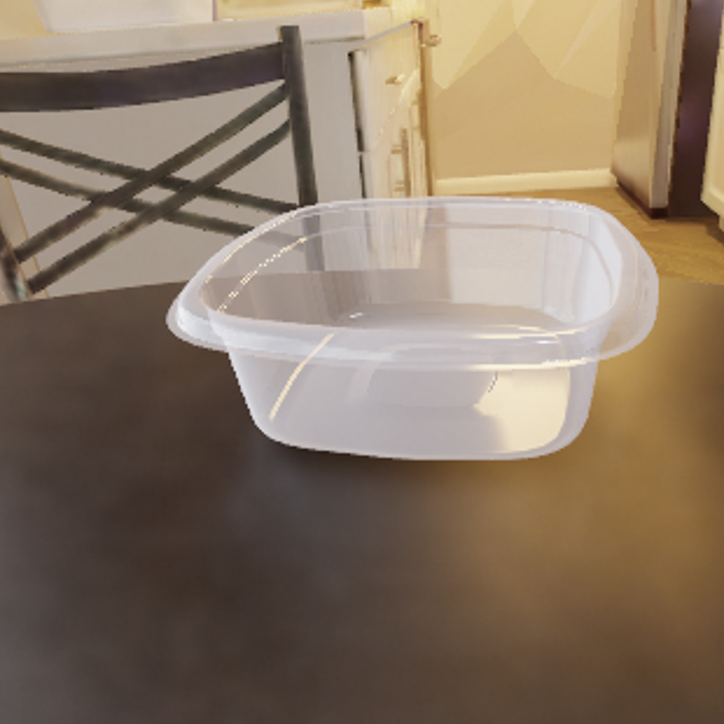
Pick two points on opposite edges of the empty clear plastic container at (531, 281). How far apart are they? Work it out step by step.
True size ≈ 15.8 cm
Edge pixels: (168, 328), (651, 328)
Apparent size = 651 − 168 = 483 px
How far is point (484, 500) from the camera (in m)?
0.224
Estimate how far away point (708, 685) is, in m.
0.158
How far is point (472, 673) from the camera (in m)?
0.166
